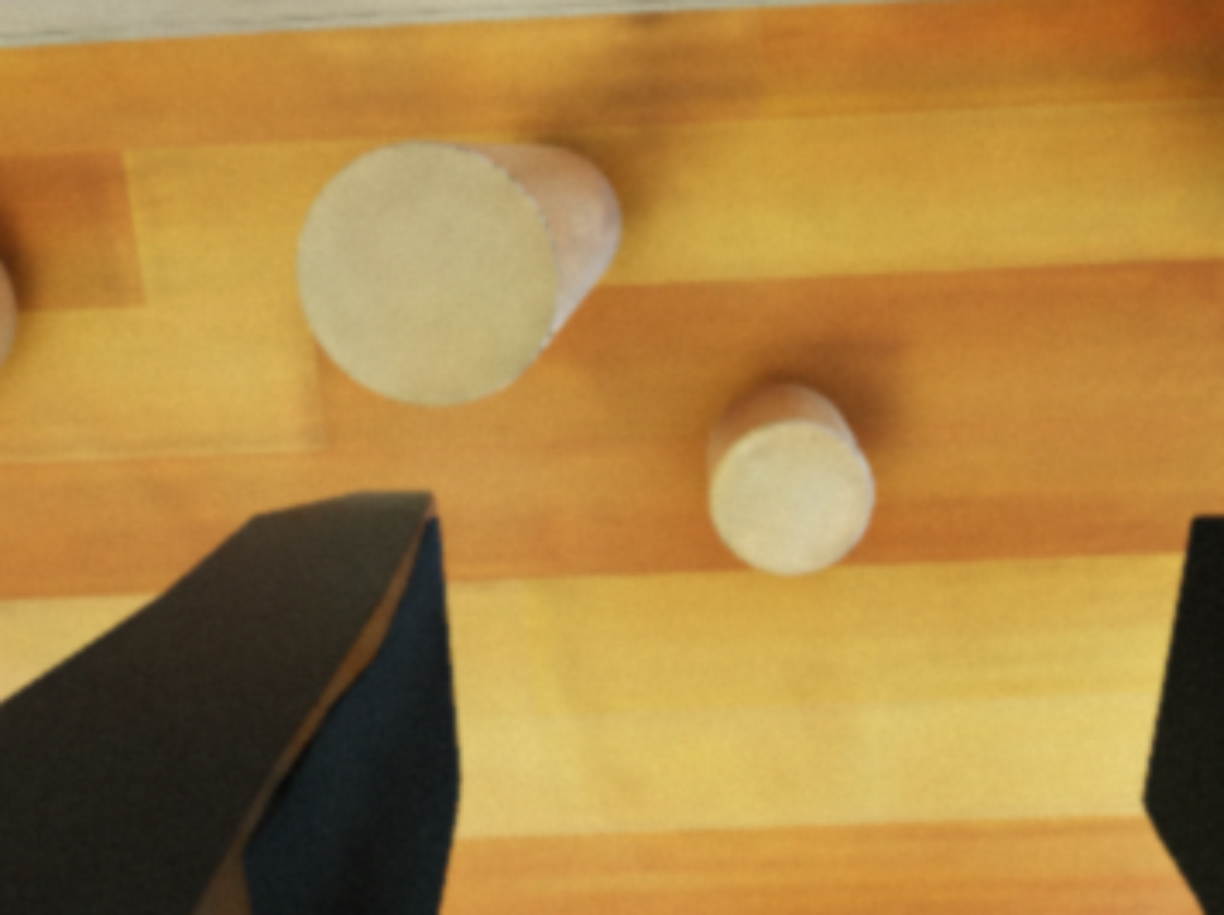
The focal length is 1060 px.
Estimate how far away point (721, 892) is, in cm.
23.5
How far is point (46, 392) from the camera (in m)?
0.211
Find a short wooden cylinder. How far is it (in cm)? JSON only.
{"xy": [786, 433], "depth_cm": 18.1}
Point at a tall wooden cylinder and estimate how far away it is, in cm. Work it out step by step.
Position in the image: (450, 224)
Edges: (457, 140), (457, 404)
Size in the image = 404 - 140 = 264 px
Physical size ≈ 2.8 cm
Distance = focal length · physical size / size in the image = 1060 · 2.8 / 264 = 11.2 cm
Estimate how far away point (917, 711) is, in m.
0.225
